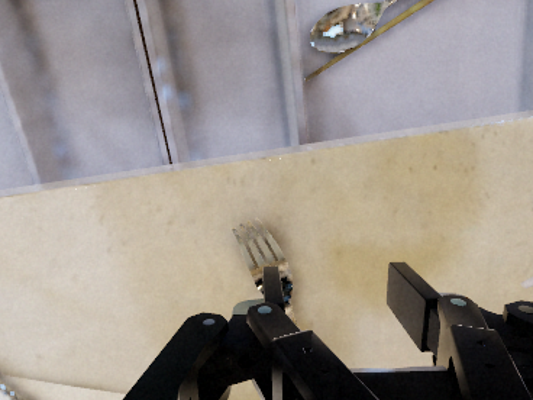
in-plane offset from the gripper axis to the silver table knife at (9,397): 210 millimeters left and 117 millimeters down
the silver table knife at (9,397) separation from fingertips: 248 millimeters
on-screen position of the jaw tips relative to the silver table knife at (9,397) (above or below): above
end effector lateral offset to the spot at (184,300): 84 millimeters left
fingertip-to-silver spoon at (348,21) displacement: 53 millimeters right, 163 millimeters up and 225 millimeters forward
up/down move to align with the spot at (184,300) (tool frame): 46 millimeters down
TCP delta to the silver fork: 13 millimeters left, 35 millimeters down and 64 millimeters forward
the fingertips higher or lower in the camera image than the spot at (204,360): higher
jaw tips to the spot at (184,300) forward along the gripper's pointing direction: 69 millimeters
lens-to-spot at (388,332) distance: 261 millimeters
